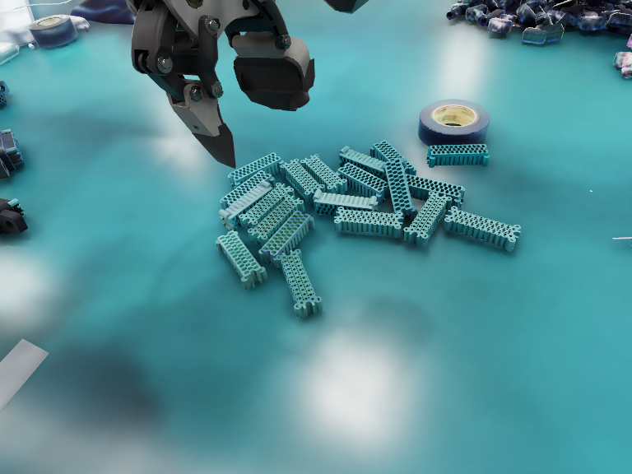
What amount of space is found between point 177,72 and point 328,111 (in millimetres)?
246

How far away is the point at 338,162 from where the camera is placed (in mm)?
401

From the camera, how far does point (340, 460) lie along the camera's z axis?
0.222 metres

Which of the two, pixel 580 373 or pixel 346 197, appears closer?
pixel 580 373

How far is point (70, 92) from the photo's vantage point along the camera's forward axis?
0.564 m

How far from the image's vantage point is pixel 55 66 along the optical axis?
0.631m

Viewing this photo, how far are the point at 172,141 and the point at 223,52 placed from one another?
22.2 cm

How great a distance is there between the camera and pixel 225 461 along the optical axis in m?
0.228

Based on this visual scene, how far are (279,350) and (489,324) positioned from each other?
133 millimetres

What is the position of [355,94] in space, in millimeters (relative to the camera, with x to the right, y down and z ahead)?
(45, -163, 487)

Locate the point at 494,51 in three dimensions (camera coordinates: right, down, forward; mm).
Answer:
(221, -229, 528)

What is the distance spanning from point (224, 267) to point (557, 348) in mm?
228

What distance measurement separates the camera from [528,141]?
1.297 feet

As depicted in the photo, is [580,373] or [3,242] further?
[3,242]

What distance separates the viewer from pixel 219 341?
0.916 feet

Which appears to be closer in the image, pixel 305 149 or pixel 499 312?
pixel 499 312

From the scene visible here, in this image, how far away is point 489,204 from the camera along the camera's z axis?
1.125 ft

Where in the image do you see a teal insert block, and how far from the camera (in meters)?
(298, 277), 0.295 meters
